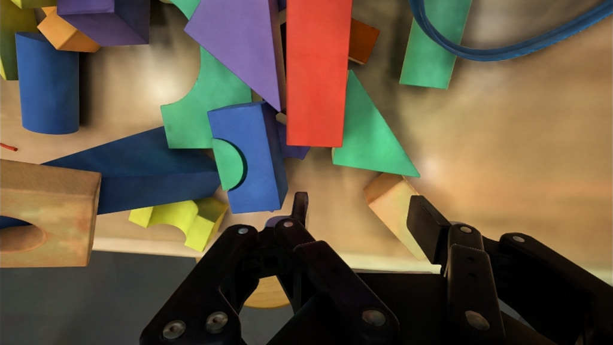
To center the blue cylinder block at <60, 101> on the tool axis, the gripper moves 9.4 inches to the left and 2.2 inches up.
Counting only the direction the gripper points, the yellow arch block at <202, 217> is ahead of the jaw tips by 2.6 inches.
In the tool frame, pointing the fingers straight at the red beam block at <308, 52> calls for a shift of 1.2 inches to the left and 3.5 inches up.
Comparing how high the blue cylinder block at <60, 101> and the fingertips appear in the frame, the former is higher.
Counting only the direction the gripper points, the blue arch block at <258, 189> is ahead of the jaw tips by 0.9 inches.
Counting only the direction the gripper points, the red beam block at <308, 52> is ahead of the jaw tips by 0.9 inches.
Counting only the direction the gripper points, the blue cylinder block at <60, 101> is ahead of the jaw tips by 3.2 inches.
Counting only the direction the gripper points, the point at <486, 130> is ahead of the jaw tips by 3.6 inches.
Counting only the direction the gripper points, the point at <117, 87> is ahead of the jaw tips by 4.2 inches.
